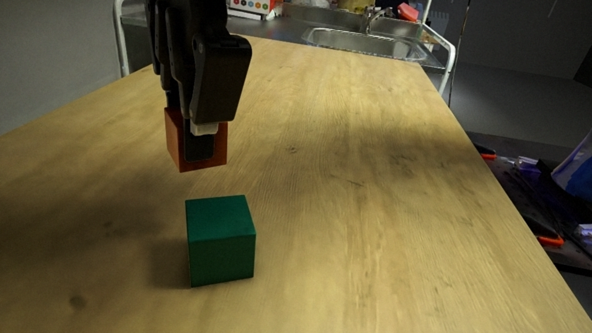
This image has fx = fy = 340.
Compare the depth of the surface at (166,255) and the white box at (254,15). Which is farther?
white box at (254,15)
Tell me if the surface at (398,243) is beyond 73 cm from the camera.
no
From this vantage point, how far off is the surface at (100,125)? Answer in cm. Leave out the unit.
47.2
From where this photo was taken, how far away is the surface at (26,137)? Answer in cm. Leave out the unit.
42.2
